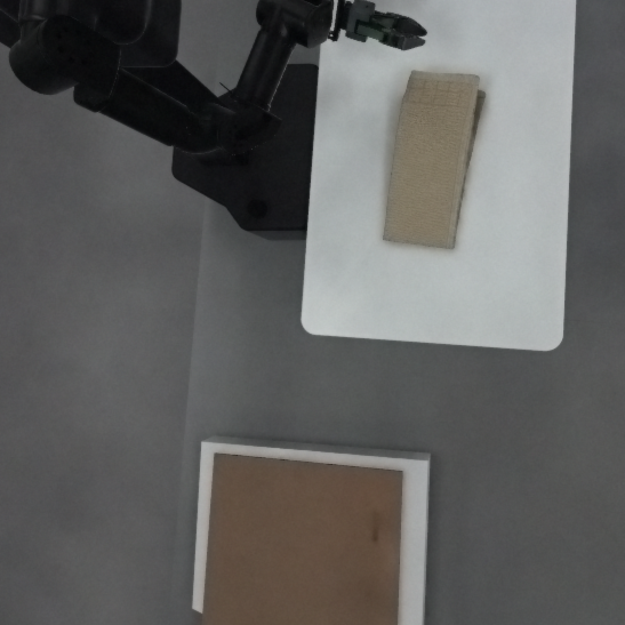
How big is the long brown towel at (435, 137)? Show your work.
Real size: about 39.2 cm
Endpoints: (414, 244), (448, 73)
Apparent size = sqrt((448 - 414)^2 + (244 - 73)^2) = 174 px
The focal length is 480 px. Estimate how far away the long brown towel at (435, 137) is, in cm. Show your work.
Depth = focal length * real size / apparent size = 480 * 39.2 / 174 = 108.1 cm
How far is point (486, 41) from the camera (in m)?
1.140
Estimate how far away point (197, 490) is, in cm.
204.2
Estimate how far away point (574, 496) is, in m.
1.751
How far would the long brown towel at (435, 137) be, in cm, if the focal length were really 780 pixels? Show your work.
Depth = focal length * real size / apparent size = 780 * 39.2 / 174 = 175.7 cm
